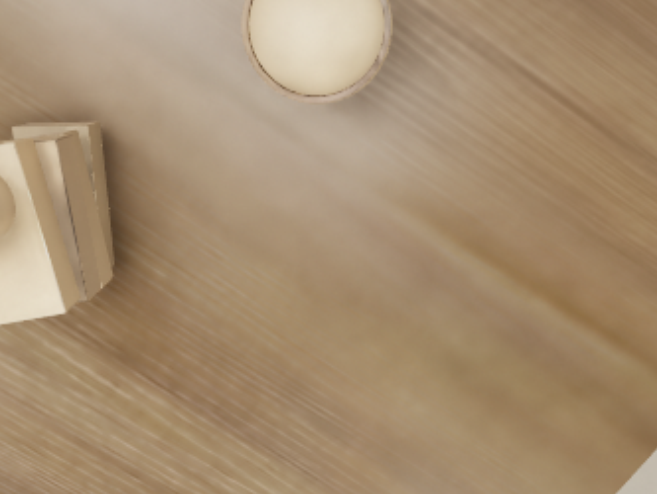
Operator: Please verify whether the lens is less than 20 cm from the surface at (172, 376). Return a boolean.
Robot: False
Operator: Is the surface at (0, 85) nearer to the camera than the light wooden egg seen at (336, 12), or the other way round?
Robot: The light wooden egg seen at (336, 12)
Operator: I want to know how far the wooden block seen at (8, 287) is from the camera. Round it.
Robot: 24 cm
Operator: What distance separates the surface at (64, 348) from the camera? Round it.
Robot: 31 cm
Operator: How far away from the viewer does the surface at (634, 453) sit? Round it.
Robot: 32 cm
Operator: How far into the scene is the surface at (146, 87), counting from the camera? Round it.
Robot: 28 cm
